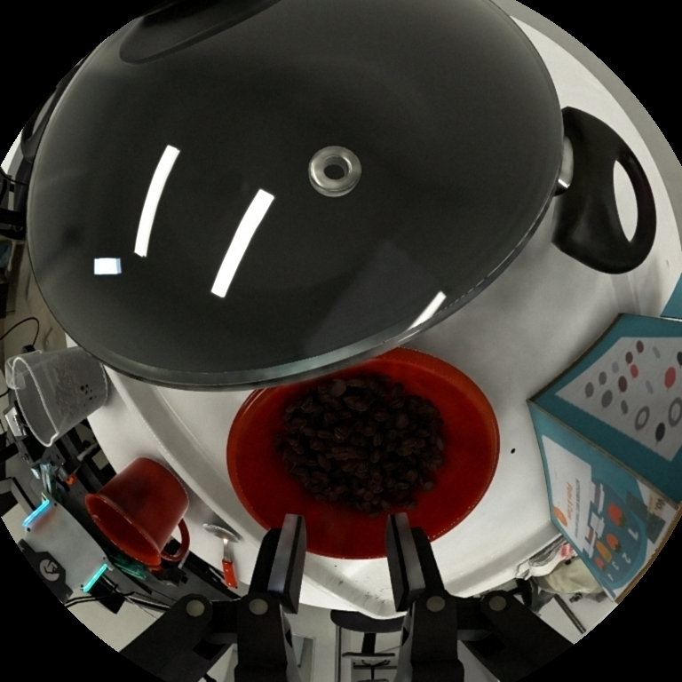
Which one is more in the foreground, the glass pot lid at column 219, row 178 or the red cup at column 132, row 518? the glass pot lid
Depth-wise, the spot at column 626, row 416 or the spot at column 550, row 344: which comes first? the spot at column 626, row 416
How far apart, point to point, are the red cup at column 132, row 518 and the spot at column 229, row 422, in mm? 128 millimeters
Relative to the black pot at column 592, row 244, how far back does the spot at column 549, row 308 sit, in mm? 107 millimeters
